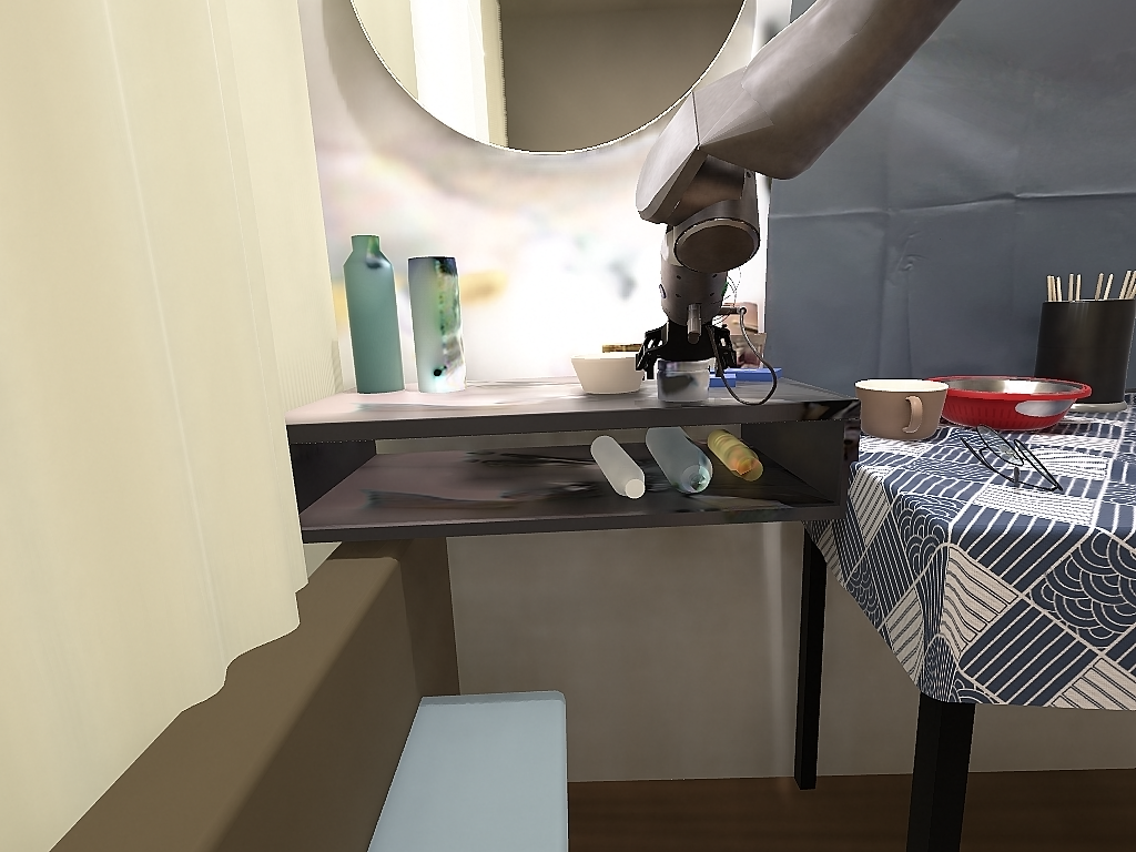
Planning a pinch grasp on the green bottle at (375, 306): how wide is it?
[1] 7 cm
[2] 2 cm
[3] 4 cm
[4] 13 cm
[1]
The green bottle at (375, 306) length?
[1] 64 cm
[2] 23 cm
[3] 38 cm
[4] 107 cm
[2]
distance the red bowl at (975, 414) and the white bottle at (601, 449)
[1] 50 cm
[2] 84 cm
[3] 143 cm
[4] 29 cm
[1]
